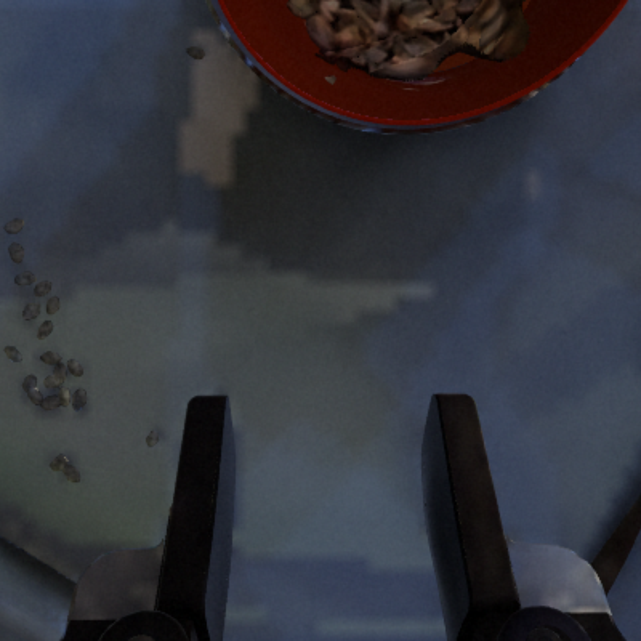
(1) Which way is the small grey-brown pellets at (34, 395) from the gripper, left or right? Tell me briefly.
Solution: Easy: left.
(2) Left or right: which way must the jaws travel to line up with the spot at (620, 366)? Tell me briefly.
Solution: Going by the photo, right.
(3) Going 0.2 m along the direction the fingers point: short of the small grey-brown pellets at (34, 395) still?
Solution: No
